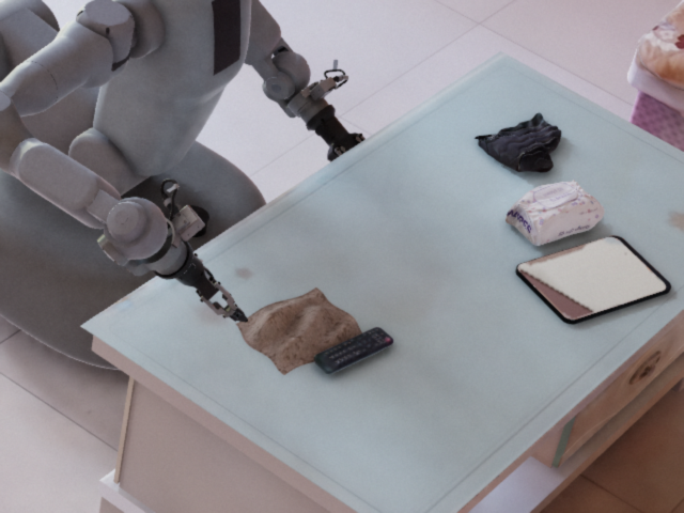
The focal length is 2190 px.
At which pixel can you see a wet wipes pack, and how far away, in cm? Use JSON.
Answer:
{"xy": [543, 226], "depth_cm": 401.9}

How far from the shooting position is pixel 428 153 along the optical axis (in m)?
4.232

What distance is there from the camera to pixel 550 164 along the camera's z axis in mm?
4251

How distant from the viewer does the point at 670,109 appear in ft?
15.856

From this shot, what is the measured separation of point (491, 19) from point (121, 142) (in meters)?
1.650

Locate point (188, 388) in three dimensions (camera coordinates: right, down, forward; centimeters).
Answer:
(-25.2, 21.7, 359.9)

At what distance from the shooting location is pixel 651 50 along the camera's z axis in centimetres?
476.7

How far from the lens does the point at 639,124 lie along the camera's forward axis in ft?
16.077

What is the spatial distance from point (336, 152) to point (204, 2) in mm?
677

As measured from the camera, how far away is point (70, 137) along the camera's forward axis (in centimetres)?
420.4

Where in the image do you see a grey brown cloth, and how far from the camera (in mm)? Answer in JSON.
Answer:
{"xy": [283, 336], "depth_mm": 3728}

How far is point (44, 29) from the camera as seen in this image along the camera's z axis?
4.242 meters

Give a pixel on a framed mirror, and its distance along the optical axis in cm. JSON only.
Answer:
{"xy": [597, 285], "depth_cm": 398.7}

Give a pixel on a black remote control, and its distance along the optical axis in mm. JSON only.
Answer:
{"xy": [367, 341], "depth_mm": 3739}

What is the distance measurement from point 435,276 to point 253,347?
414 millimetres

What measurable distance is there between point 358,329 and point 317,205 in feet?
1.132

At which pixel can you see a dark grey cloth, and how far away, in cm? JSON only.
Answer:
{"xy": [530, 150], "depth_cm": 424.4}

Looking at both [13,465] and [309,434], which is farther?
[13,465]

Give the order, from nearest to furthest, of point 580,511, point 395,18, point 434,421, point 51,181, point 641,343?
point 51,181 < point 434,421 < point 641,343 < point 580,511 < point 395,18

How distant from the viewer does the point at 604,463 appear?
4.293 m

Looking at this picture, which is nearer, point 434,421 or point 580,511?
point 434,421

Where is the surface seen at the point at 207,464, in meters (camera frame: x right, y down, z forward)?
(-0.227, 0.351, 3.701)
